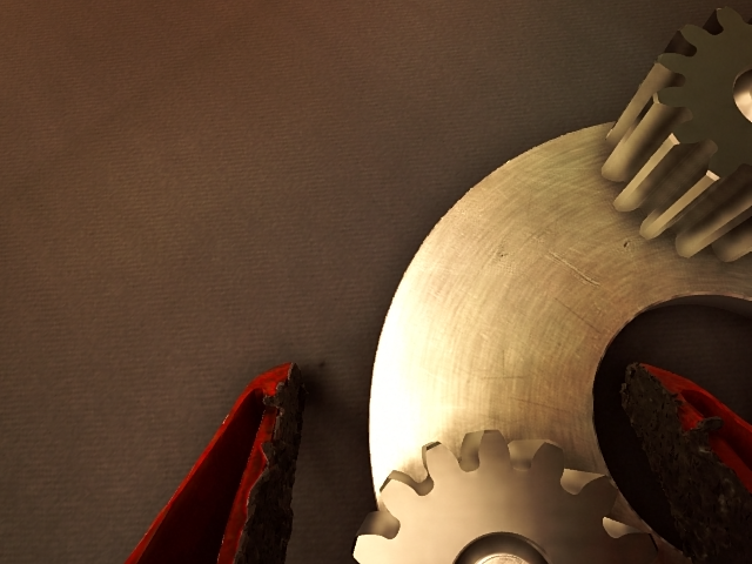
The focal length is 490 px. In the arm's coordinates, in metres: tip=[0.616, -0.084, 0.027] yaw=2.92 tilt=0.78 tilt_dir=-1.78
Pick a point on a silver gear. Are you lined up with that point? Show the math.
Silver gear: pixel (693, 119)
Going straight down, the gripper lands at: (458, 393)
Offset right in the picture: about 0.039 m
Offset up in the picture: about 0.043 m
Picture right, in the arm's axes = (cos(yaw), sin(yaw)) = (cos(2.92), sin(2.92)) = (-0.976, 0.220)
Picture up, in the arm's axes = (-sin(yaw), cos(yaw)) = (-0.220, -0.976)
Move = offset right * picture right + offset up * picture up = 0.039 * (-0.976, 0.220) + 0.043 * (-0.220, -0.976) = (-0.048, -0.033) m
Target = tip + move = (0.616, -0.084) + (-0.048, -0.033) = (0.568, -0.117) m
Distance to move = sqrt((-0.048)^2 + (-0.033)^2) = 0.058 m
Lined up (within 0.02 m)? 0.058 >= 0.02, so no
